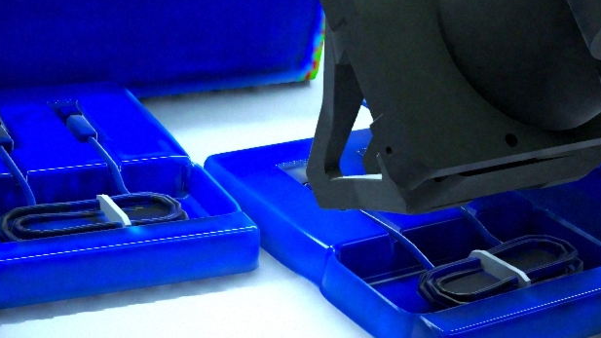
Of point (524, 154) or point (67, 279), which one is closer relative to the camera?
point (524, 154)

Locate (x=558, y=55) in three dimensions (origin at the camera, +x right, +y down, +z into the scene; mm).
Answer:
(62, -27, 324)

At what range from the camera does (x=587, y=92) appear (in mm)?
334

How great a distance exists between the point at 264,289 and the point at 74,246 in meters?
0.067

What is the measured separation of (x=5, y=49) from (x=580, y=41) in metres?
0.309

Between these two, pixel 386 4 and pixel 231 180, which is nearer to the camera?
pixel 386 4

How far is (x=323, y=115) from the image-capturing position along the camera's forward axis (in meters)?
0.415

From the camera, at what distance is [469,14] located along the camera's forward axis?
338 mm

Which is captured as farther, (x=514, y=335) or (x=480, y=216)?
(x=480, y=216)

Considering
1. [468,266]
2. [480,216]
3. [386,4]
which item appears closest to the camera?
[386,4]

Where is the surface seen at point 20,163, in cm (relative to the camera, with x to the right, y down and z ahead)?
(-10.2, -0.2, 49.7)

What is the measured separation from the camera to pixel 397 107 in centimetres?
33.1

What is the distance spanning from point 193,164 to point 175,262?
68mm

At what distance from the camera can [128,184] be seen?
50.9cm

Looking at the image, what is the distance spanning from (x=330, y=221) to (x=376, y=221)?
0.059 feet

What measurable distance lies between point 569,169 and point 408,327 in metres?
0.079

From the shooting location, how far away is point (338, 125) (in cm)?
41.1

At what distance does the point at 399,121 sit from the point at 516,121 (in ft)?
0.117

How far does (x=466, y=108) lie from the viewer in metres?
0.342

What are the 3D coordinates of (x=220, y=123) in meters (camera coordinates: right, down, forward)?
(-0.035, -0.020, 0.594)

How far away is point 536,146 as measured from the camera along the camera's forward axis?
0.348 metres

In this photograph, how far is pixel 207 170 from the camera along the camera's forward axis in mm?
515

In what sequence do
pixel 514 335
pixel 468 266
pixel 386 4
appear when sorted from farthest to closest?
pixel 468 266
pixel 514 335
pixel 386 4
